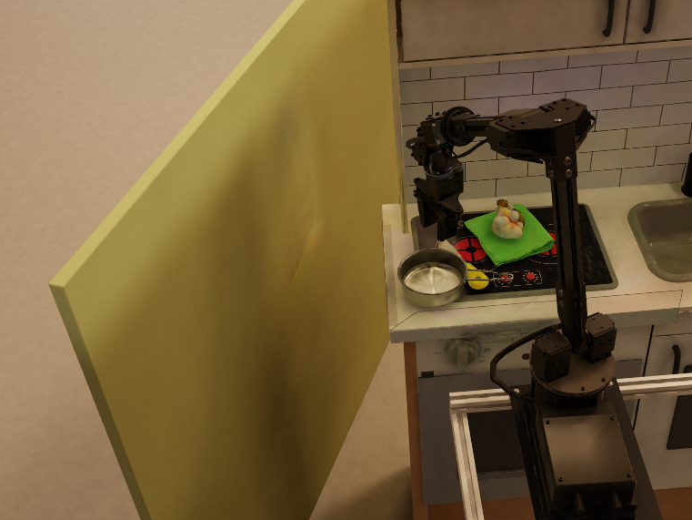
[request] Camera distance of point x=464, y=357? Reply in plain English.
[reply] Relative to the camera, point x=464, y=357 sits at a depth of 1.3 metres.
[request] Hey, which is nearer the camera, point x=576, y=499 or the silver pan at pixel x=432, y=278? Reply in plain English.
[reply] For point x=576, y=499 versus the silver pan at pixel x=432, y=278, closer to the camera is point x=576, y=499.
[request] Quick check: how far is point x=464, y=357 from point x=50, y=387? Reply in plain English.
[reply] The direct distance between point x=464, y=357 and point x=50, y=387 works out to 1.2 metres.
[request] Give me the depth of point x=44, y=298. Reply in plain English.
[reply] Relative to the camera, point x=44, y=298 sits at a depth of 2.4 metres.
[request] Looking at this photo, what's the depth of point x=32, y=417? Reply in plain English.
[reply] From where the picture was taken, point x=32, y=417 is about 2.1 metres away.
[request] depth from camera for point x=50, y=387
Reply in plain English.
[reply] From the lens, point x=50, y=387 is about 2.2 metres away.
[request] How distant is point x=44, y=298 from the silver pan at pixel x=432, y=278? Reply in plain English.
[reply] Going straight from the silver pan at pixel x=432, y=278 to point x=44, y=298 covers 1.4 metres.
